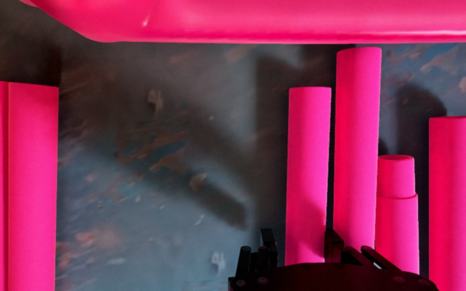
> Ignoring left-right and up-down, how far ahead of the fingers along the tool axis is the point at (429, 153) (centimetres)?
1.0 centimetres
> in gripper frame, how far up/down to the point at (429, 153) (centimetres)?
up by 5.8 centimetres
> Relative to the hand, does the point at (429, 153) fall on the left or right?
right
